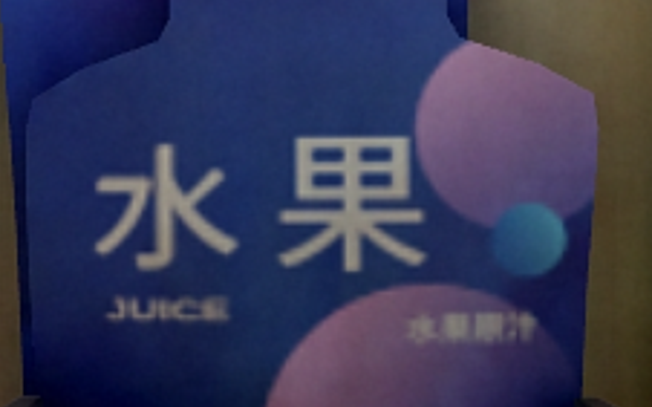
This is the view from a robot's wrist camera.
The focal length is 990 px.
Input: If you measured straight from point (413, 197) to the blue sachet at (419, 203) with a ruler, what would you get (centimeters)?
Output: About 0.1cm.
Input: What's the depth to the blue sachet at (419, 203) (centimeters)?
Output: About 11.5cm.
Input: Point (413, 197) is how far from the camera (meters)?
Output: About 0.115m.
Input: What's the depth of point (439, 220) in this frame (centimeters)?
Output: About 11.5cm.
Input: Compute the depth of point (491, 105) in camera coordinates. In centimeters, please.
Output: About 11.6cm.
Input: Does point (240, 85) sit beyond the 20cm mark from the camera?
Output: No.
